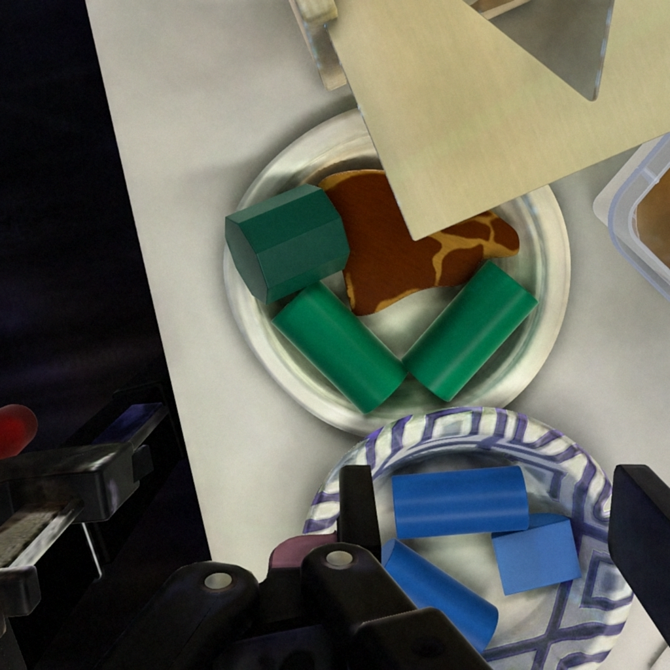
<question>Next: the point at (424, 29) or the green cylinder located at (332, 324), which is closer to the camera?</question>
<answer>the point at (424, 29)</answer>
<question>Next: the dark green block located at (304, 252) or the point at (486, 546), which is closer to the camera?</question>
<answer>the dark green block located at (304, 252)</answer>
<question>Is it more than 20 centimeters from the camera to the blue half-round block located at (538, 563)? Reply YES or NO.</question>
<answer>YES</answer>
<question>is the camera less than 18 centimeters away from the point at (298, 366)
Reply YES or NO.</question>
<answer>NO</answer>
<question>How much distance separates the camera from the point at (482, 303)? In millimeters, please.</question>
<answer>329 millimeters</answer>
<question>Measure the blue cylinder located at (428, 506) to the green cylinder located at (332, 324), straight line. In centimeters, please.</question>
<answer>9.3 centimeters</answer>
